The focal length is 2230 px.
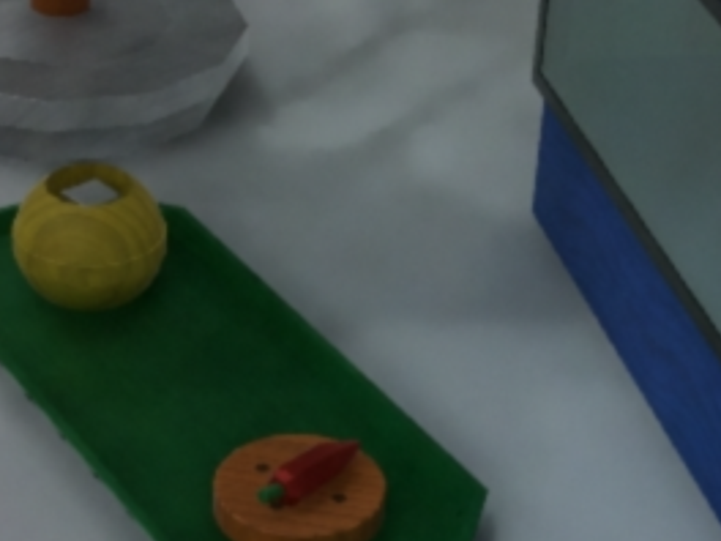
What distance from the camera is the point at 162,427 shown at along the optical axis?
0.496m

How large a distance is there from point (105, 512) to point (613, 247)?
0.462ft

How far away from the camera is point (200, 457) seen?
48.7 centimetres

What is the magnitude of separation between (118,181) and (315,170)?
0.276 ft

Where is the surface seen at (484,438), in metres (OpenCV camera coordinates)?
(0.028, 0.038, 0.507)

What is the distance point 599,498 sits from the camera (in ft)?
1.605

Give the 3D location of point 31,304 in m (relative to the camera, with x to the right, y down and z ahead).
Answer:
(-0.078, 0.008, 0.537)

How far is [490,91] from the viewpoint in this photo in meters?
0.660

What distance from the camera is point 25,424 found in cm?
50.2

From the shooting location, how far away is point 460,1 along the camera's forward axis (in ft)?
2.343

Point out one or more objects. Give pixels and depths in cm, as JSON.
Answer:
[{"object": "yellow rounded toy food", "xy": [83, 241], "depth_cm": 52.2}]

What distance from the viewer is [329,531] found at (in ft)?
1.495

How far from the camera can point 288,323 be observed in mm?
529

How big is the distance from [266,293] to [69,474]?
7.5 centimetres
